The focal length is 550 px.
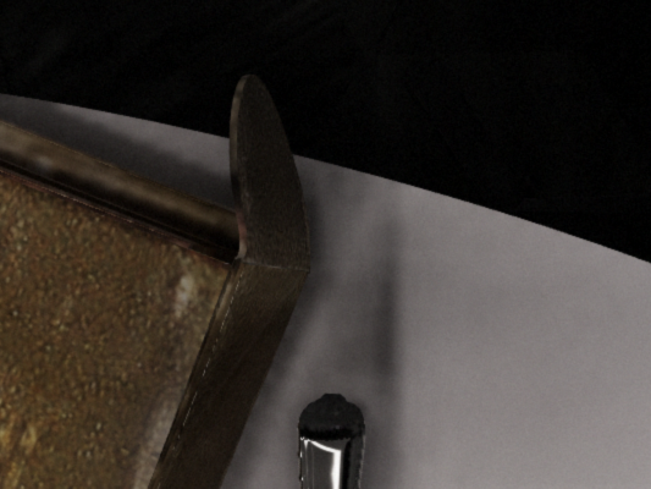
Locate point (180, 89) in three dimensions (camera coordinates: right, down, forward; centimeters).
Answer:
(-24.2, -25.8, 91.4)

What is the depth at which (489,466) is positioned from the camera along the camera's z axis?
163 millimetres

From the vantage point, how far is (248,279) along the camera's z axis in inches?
3.89

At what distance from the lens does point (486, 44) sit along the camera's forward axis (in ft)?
2.995

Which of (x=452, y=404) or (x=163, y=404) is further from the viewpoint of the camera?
(x=452, y=404)

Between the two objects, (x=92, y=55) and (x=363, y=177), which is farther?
(x=92, y=55)

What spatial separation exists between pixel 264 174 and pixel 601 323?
0.115 meters

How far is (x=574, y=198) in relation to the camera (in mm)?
691

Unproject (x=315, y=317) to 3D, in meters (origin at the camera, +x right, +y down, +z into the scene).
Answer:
(-0.003, 0.021, 0.161)

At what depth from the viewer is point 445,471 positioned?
163 mm

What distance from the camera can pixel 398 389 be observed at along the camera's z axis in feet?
0.532

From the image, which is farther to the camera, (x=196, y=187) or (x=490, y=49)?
(x=490, y=49)

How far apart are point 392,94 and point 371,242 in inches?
31.52

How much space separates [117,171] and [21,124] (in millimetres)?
66

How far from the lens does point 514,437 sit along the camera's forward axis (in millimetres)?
163

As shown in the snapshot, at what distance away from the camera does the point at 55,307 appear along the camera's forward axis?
0.097 meters

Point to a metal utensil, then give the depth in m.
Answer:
[320, 461], 0.156 m

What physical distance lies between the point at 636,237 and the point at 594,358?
1.551 feet
